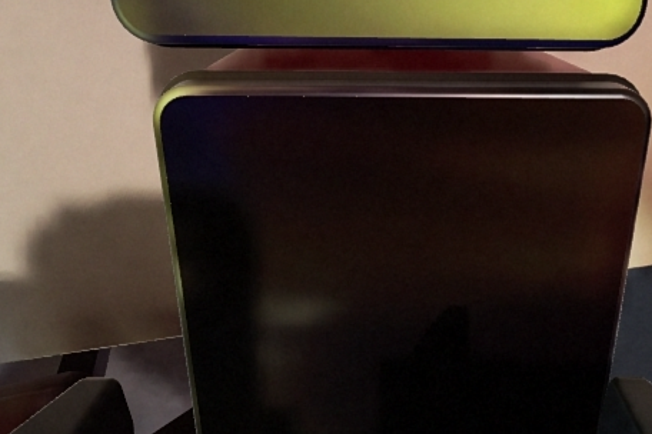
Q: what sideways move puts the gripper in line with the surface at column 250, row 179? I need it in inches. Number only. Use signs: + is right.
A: -1
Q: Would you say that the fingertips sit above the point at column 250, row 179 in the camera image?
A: no
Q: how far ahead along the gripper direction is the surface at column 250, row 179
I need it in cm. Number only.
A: 5
